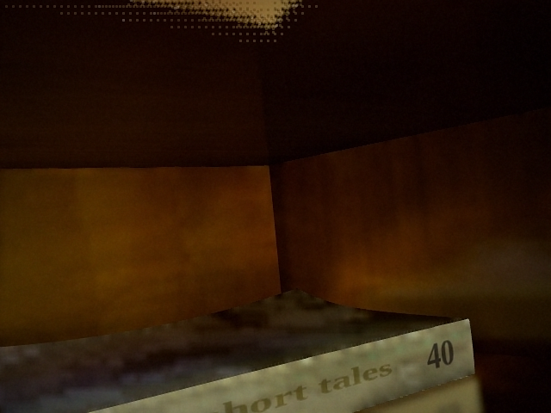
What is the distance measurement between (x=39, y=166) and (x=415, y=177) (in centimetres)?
16.8

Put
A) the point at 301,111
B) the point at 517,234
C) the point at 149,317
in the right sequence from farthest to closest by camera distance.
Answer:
the point at 149,317 > the point at 517,234 > the point at 301,111

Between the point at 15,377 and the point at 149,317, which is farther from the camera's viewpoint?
the point at 149,317

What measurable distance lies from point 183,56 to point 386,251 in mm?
204

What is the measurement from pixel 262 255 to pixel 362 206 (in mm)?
72

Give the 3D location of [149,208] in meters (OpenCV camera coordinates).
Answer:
(-0.063, 0.001, 0.324)

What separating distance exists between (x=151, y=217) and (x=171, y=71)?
7.44 inches

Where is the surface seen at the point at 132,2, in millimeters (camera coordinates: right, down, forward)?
(-22, -31, 99)

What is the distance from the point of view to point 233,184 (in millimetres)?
361

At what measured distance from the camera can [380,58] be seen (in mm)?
150

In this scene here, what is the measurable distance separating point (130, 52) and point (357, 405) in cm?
13.7

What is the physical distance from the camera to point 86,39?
0.377 ft

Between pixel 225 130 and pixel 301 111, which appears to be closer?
pixel 301 111

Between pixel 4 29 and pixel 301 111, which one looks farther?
pixel 301 111

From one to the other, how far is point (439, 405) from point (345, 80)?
0.363 ft

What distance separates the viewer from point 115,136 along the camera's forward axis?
223 millimetres

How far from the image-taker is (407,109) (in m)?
0.23

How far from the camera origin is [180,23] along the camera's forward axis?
11.1cm

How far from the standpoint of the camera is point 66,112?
17.5 cm

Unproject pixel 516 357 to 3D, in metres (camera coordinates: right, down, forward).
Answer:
(0.098, 0.062, 0.266)

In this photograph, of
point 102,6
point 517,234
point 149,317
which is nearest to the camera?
point 102,6

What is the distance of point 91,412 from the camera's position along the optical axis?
0.532ft

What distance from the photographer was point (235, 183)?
0.36 metres
